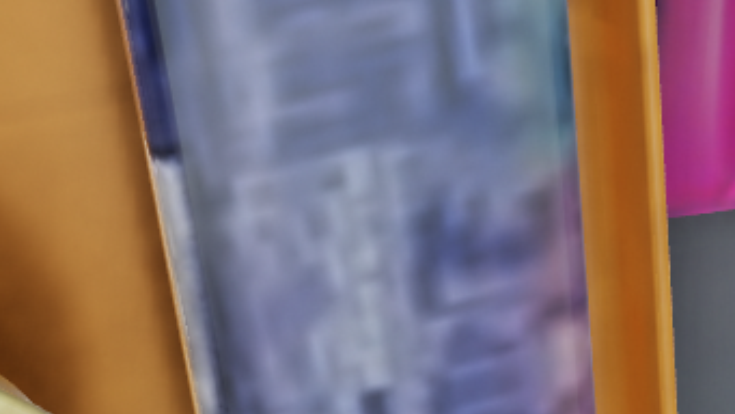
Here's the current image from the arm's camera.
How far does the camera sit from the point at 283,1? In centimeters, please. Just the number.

26.5

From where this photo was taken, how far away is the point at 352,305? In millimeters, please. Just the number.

287

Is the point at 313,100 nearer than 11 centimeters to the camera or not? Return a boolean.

False

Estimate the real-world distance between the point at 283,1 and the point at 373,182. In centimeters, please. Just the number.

3.4

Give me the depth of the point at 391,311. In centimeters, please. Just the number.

28.9

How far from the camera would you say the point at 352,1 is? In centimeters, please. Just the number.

26.8

